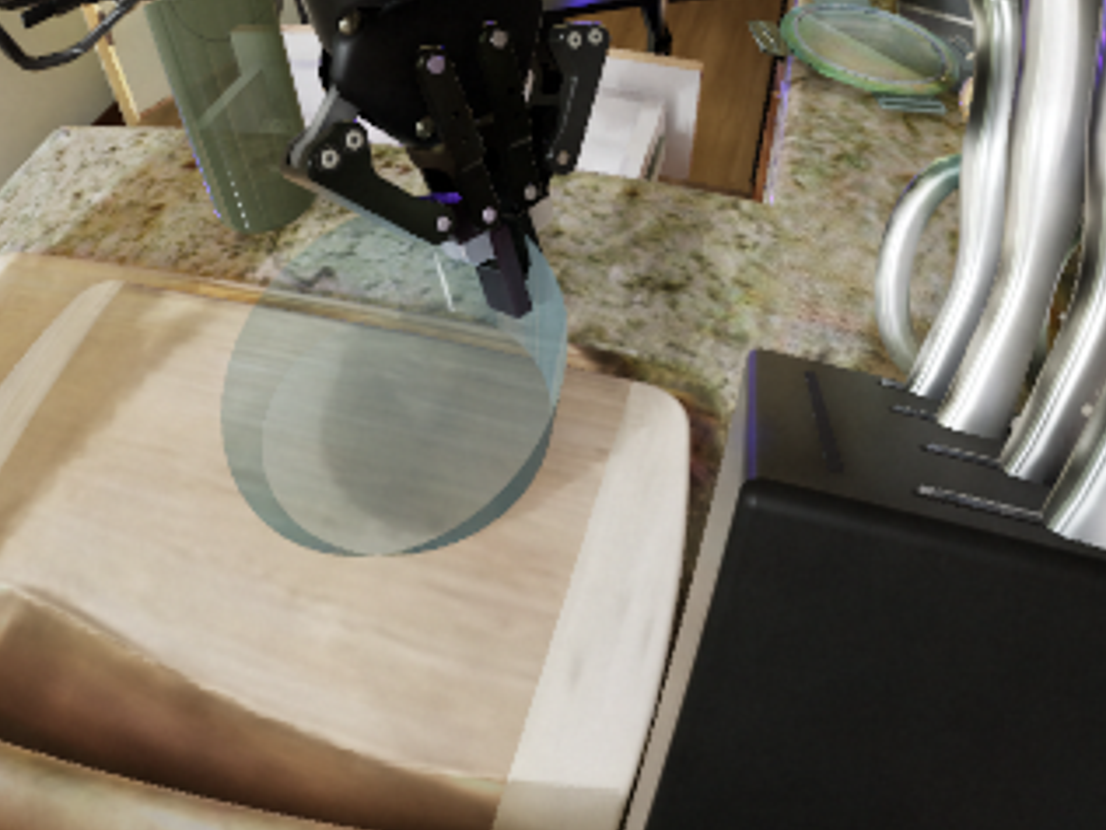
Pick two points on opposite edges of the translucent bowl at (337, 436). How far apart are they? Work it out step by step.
Physical size ≈ 13.4 cm
Opposite edges: (227, 373), (555, 409)
Apparent size = √((555 - 227)² + (409 - 373)²) = 330 px
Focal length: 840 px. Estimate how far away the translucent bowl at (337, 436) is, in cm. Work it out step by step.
Depth = focal length · physical size / apparent size = 840 · 13.4 / 330 = 34.1 cm
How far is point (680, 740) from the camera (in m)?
0.142
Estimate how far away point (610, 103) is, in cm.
67.1
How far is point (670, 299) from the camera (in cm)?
43.9
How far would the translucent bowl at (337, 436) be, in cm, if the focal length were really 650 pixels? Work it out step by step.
Depth = focal length · physical size / apparent size = 650 · 13.4 / 330 = 26.4 cm
